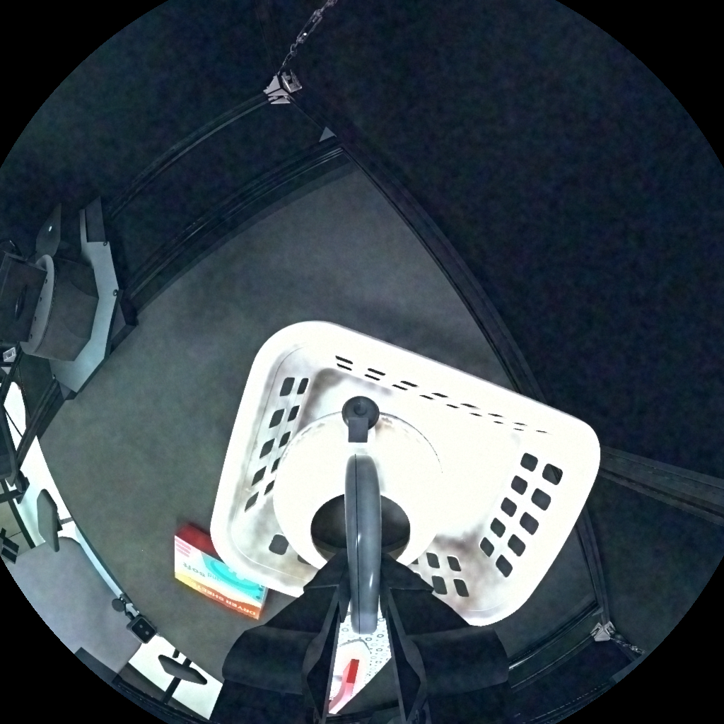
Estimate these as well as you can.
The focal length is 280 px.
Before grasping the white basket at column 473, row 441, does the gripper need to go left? No.
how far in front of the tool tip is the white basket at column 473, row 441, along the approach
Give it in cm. 15.9 centimeters.
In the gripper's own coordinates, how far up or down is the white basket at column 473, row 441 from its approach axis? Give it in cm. 1.3 centimeters up.
